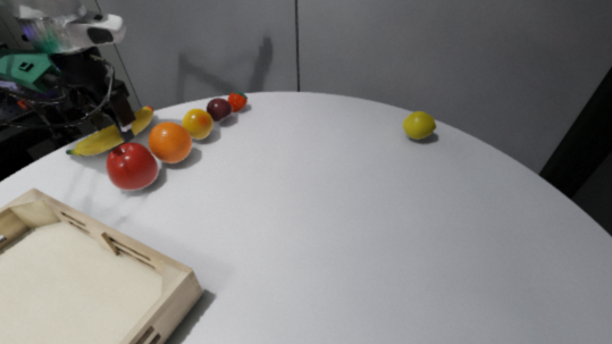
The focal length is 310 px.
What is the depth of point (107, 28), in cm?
45.8
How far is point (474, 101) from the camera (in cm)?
105.3
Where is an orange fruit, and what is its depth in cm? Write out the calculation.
Pixel: (170, 137)
Edge pixels: (170, 122), (170, 163)
Apparent span = 163 - 122 = 41 px
Actual span: about 7.0 cm
Distance = focal length * actual span / apparent span = 310 * 7.0 / 41 = 52.9 cm
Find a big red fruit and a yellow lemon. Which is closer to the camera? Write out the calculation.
Big red fruit: pixel (141, 173), depth: about 48.6 cm
Yellow lemon: pixel (413, 124), depth: about 57.7 cm
Depths: 48.6 < 57.7
Answer: big red fruit
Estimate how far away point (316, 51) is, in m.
1.22
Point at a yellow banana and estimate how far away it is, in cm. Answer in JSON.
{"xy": [102, 140], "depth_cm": 57.1}
